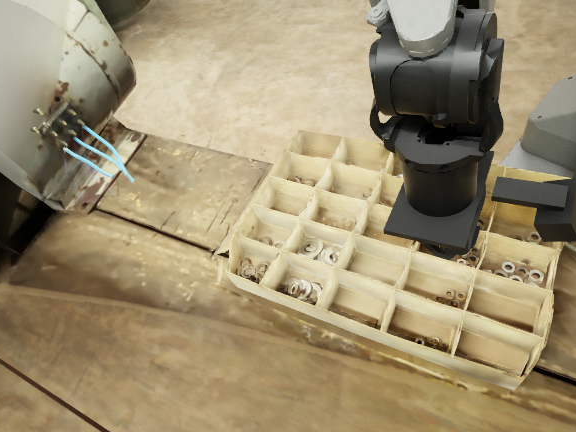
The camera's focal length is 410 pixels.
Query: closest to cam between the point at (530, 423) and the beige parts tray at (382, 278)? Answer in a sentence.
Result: The closer one is the point at (530, 423).
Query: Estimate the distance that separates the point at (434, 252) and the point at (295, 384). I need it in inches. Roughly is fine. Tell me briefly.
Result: Best guess: 7 inches.
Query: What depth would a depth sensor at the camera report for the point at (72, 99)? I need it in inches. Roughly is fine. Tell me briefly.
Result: Roughly 22 inches.
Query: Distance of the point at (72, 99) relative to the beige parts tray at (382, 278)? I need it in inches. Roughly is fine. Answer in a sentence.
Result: My estimate is 18 inches.
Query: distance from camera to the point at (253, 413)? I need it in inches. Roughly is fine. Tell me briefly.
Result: Depth: 15 inches.
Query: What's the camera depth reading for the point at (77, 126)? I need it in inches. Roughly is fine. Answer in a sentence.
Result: I'd say 22 inches.
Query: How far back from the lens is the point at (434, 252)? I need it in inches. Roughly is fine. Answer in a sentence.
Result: It's roughly 16 inches from the lens.
